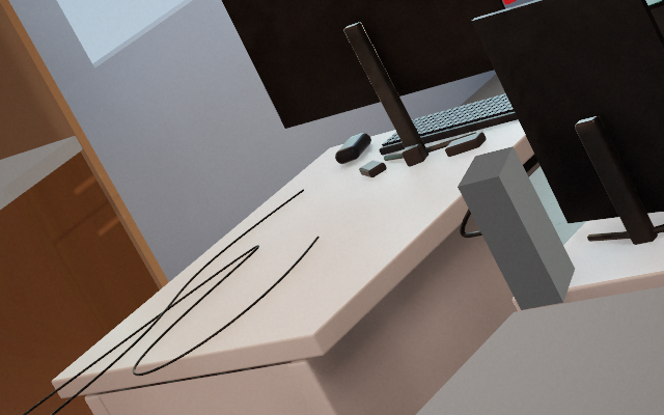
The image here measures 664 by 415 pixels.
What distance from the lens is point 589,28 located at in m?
2.865

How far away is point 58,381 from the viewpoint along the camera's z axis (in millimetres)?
3885

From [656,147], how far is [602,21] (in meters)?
0.205

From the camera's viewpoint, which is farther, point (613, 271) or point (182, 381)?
point (182, 381)

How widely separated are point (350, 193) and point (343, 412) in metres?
0.740

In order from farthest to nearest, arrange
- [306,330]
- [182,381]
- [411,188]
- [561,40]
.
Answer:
1. [411,188]
2. [182,381]
3. [306,330]
4. [561,40]

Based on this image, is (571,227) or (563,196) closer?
(563,196)

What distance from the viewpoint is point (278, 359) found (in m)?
3.448

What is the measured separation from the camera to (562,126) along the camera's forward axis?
297.7 centimetres

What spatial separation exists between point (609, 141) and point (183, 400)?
3.653 ft

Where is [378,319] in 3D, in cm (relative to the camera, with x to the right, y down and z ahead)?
(8.2, 19.9, 354.7)

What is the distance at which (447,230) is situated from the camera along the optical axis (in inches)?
143.19

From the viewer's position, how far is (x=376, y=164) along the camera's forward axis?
4.118m

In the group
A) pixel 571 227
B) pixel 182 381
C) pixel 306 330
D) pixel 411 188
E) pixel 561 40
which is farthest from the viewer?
pixel 571 227

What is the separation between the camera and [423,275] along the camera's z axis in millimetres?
3648

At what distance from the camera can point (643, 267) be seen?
9.485 feet

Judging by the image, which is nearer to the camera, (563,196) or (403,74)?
(563,196)

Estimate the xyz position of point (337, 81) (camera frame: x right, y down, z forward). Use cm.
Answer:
(1.2, -25.9, 407.6)

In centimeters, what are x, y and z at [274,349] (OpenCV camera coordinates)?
(-10.0, 24.5, 344.0)

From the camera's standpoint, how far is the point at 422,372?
3.603 meters

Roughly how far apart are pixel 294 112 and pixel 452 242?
0.621 meters

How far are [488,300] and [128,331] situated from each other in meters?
0.732

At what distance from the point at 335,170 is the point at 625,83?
4.959 feet
